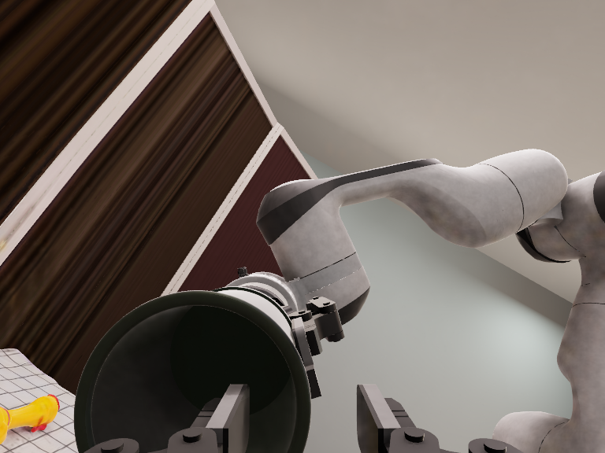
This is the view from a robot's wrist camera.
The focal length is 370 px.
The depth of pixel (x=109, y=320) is 42.9 inches.
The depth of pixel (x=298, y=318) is 9.5 inches.
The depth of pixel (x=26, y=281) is 33.9 inches.
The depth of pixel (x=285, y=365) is 9.2 inches.
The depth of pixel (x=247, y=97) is 50.7 inches.
